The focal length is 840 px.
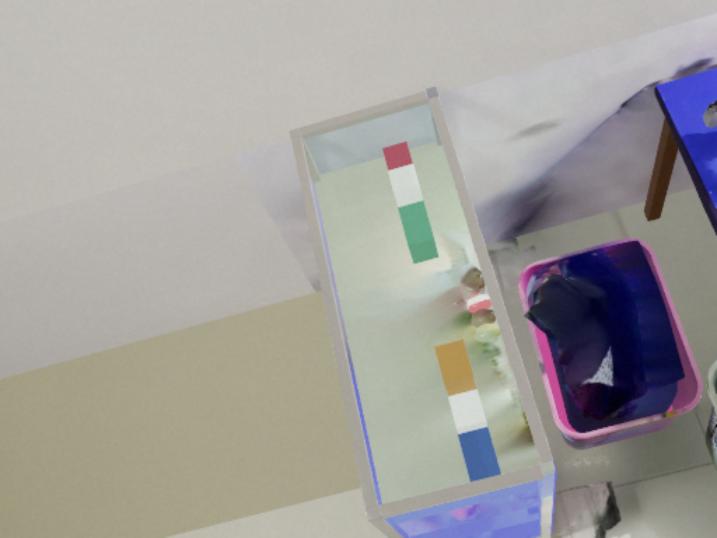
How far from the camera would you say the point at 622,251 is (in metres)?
2.625

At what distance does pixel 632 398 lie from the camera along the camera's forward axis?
246.1cm

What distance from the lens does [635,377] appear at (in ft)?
8.083

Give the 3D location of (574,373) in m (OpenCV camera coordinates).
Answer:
(0.646, 0.311, 2.494)

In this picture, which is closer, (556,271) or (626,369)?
(626,369)

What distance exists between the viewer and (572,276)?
2.591 metres

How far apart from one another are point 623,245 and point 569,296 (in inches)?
13.00

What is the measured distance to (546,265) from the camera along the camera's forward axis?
2.689m

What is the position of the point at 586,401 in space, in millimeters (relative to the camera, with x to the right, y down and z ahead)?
(676, 393, 2481)

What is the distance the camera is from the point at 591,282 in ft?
8.282

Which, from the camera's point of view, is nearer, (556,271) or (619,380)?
(619,380)

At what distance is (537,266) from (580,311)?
288mm

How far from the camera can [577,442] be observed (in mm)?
2579

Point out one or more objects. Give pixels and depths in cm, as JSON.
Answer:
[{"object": "dark clothes", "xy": [622, 307], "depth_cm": 248.4}]

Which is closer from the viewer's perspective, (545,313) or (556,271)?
(545,313)

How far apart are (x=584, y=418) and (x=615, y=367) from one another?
0.607ft

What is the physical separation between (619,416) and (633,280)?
414 millimetres

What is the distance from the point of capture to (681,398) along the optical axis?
2.607m
